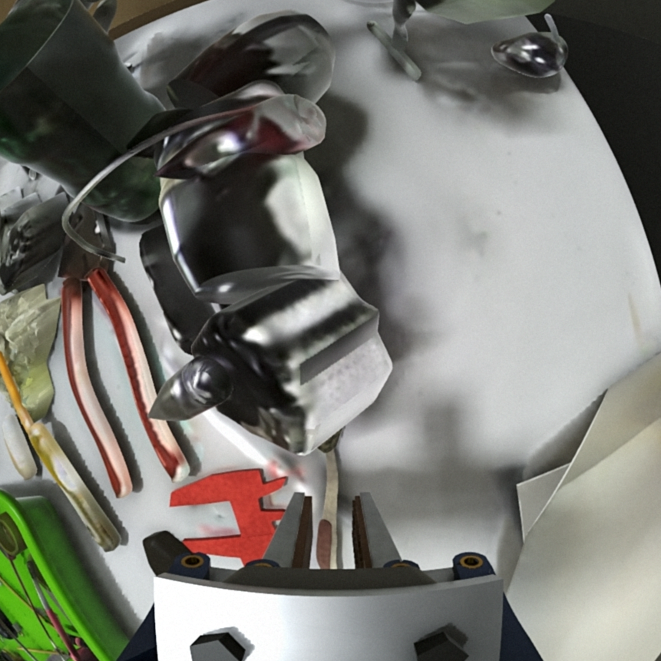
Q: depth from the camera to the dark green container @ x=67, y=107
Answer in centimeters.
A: 8.3
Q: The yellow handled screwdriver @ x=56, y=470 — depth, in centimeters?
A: 15.6
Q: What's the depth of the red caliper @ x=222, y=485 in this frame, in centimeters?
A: 17.1
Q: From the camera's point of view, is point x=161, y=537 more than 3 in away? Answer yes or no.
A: yes
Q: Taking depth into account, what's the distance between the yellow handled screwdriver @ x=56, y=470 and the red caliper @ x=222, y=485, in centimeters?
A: 10.7
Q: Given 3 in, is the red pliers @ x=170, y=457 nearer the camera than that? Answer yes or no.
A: no
